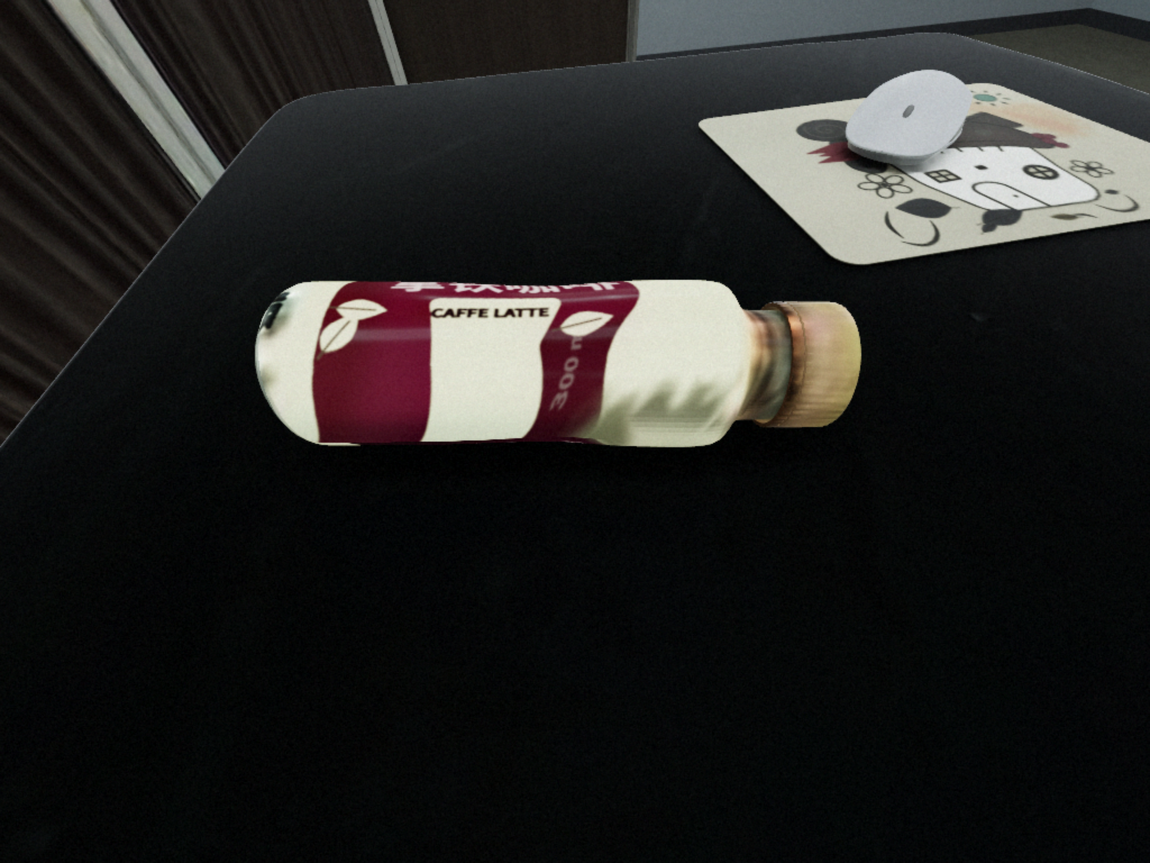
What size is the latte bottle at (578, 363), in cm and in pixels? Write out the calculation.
Real size ≈ 15.2 cm
Edges: (255, 363), (790, 363)
Size in the image = 790 − 255 = 535 px
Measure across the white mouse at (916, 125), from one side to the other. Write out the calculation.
Real size ≈ 6.0 cm
Edges: (878, 87), (942, 151)
Size in the image = √((942 − 878)² + (151 − 87)²) = 91 px
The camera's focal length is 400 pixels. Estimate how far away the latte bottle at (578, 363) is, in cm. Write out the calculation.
Distance = focal length × real size ÷ size in the image = 400 × 15.2 ÷ 535 = 11.4 cm
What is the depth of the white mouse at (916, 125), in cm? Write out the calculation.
Distance = focal length × real size ÷ size in the image = 400 × 6.0 ÷ 91 = 26.4 cm
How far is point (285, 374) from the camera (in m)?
0.114
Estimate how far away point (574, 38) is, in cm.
84.2
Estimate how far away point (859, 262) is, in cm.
20.2
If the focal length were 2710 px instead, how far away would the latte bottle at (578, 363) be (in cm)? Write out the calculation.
Distance = focal length × real size ÷ size in the image = 2710 × 15.2 ÷ 535 = 77.0 cm
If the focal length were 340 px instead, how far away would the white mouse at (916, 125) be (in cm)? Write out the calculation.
Distance = focal length × real size ÷ size in the image = 340 × 6.0 ÷ 91 = 22.4 cm
